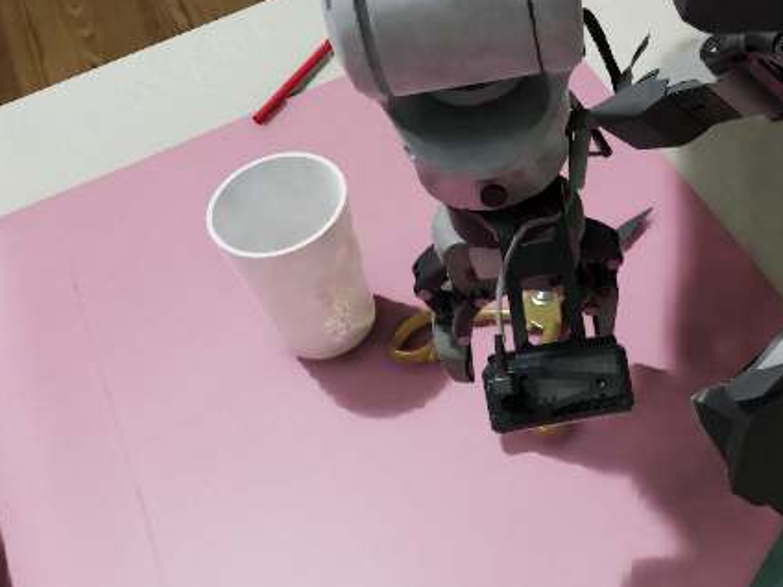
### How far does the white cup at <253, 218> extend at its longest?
12.7 centimetres

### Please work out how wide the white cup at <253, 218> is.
7.6 centimetres

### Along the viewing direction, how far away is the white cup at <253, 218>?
74.1 centimetres

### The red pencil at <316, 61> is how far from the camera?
94.3 centimetres

